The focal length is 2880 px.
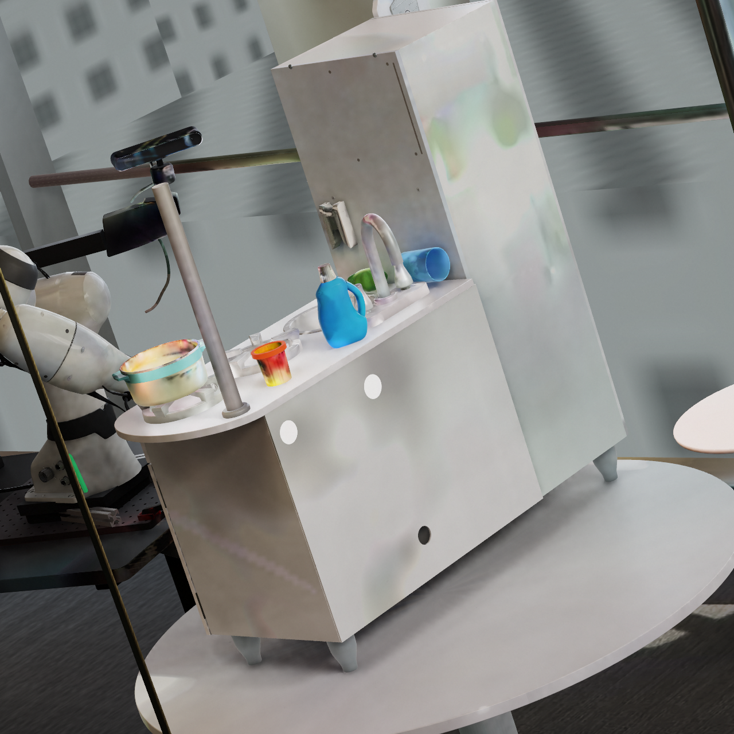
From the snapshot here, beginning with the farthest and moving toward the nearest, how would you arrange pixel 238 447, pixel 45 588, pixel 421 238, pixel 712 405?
1. pixel 712 405
2. pixel 45 588
3. pixel 421 238
4. pixel 238 447

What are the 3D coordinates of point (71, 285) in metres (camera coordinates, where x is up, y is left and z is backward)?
(0.142, 0.512, -5.000)

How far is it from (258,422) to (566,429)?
0.67 metres

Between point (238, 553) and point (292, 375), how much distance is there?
0.953ft

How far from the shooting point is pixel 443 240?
4.51m

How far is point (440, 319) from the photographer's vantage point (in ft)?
14.61

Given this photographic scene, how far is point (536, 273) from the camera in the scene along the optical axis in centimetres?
463.0

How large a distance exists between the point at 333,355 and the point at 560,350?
49.6 centimetres

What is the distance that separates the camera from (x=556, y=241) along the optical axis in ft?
15.31

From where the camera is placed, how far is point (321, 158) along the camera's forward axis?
461.7 cm

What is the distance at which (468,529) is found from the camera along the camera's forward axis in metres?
4.49

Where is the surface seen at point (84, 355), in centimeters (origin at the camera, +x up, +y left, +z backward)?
(1.9, 45.8, -466.3)

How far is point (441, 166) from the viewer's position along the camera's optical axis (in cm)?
448.0

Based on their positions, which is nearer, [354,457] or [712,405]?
[354,457]

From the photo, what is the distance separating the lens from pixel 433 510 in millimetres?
4431

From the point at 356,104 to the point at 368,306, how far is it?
0.33 m

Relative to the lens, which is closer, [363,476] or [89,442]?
[363,476]
